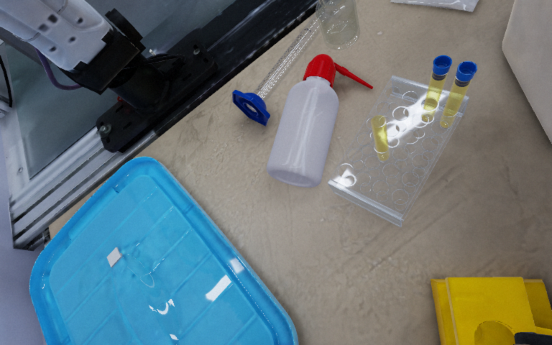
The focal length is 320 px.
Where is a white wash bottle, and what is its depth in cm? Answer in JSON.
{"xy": [305, 139], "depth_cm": 30.4}
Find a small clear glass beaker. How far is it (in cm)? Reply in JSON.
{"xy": [330, 24], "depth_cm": 35.7}
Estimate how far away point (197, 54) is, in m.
0.441
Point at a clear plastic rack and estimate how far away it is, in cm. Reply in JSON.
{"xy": [366, 156], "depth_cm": 29.9}
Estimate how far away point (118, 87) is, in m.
0.391
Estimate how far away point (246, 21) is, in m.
0.466
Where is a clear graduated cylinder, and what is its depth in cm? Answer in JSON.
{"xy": [256, 108], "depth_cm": 37.0}
